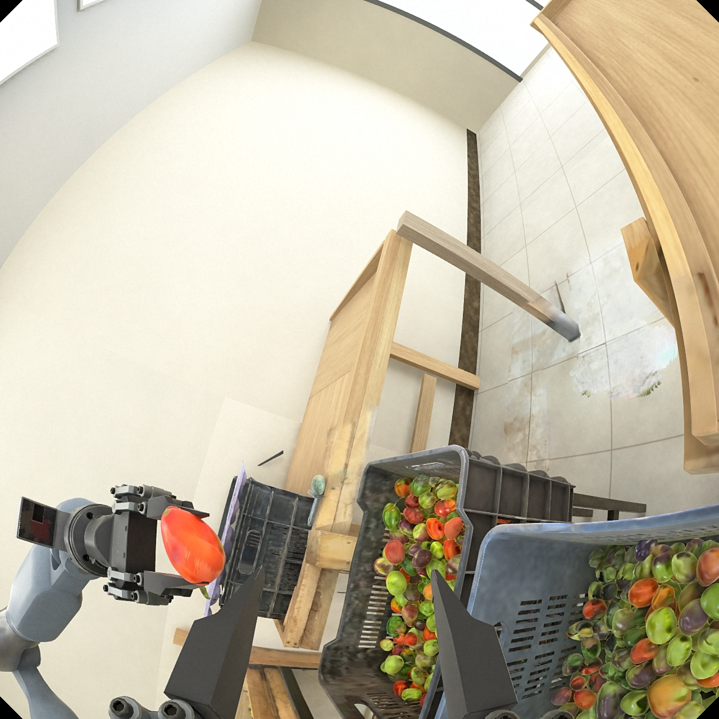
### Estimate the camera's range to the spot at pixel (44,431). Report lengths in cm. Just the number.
103.4

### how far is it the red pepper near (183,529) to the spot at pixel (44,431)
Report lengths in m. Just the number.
1.622

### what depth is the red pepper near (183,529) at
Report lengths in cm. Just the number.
13.8

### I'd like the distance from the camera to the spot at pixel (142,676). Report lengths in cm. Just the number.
81.9

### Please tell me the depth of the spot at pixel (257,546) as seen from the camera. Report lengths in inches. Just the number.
48.1

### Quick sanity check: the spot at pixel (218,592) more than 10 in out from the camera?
yep

